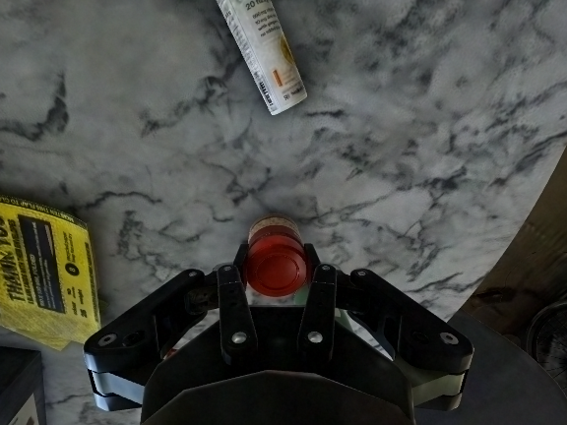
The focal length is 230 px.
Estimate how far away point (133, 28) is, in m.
0.147
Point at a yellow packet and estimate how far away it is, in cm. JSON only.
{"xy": [54, 292], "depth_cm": 20.8}
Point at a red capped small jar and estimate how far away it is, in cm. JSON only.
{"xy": [278, 226], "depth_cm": 17.0}
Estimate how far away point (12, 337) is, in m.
0.245
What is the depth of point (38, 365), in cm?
25.9
